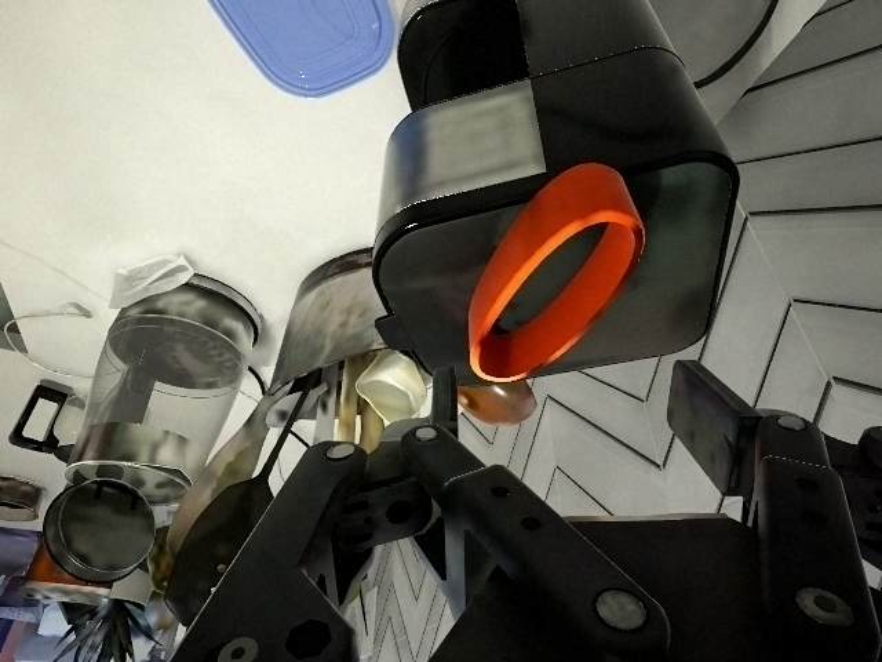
delta to the cream utensil seen at [386, 396] (gripper frame) - Left 93 mm, down 164 mm, forward 313 mm
delta to the surface at [265, 191] (gripper frame) - Left 214 mm, up 22 mm, forward 388 mm
delta to the surface at [699, 102] (gripper frame) - Right 72 mm, up 86 mm, forward 96 mm
delta to the surface at [193, 28] (gripper frame) - Left 228 mm, up 150 mm, forward 306 mm
the orange ring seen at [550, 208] vertical offset from gripper line, gripper frame - Up 47 mm
camera depth of the orange ring - 201 mm
